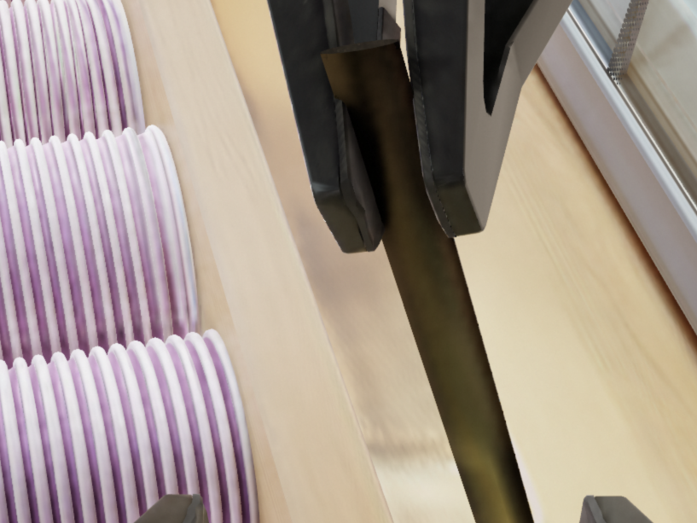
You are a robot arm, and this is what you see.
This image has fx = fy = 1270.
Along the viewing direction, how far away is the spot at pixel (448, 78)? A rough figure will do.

15 centimetres

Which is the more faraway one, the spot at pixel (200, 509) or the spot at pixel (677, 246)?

the spot at pixel (677, 246)

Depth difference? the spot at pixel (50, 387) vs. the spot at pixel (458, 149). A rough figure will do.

31 centimetres

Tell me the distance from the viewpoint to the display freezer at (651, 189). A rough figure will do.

71 centimetres

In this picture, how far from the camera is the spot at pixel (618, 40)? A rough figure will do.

75 centimetres

